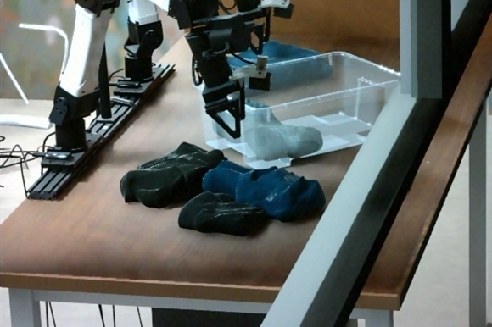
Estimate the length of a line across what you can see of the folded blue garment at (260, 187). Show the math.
True size ~ 22.6 cm
Edge pixels: (209, 170), (319, 208)
Apparent size = sqrt((319 - 209)**2 + (208 - 170)**2) = 116 px
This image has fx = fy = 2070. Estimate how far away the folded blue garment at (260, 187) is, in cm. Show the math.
Distance from the camera = focal length * true size / apparent size = 2070 * 22.6 / 116 = 403.3 cm
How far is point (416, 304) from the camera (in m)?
5.403
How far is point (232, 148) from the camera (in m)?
4.337
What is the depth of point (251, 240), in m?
3.827
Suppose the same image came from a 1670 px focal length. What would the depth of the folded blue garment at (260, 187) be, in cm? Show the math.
Distance from the camera = focal length * true size / apparent size = 1670 * 22.6 / 116 = 325.4 cm
